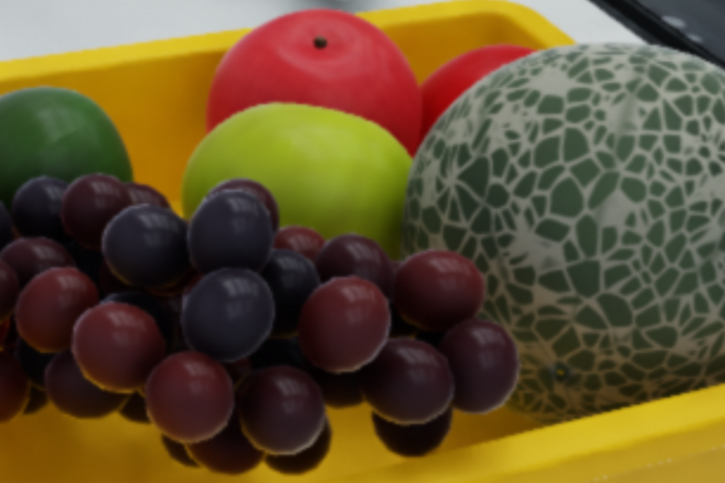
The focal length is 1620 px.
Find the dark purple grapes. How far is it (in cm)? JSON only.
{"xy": [105, 327], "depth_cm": 38.7}
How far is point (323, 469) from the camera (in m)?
0.50
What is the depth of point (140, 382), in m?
0.39
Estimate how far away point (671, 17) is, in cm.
79.6
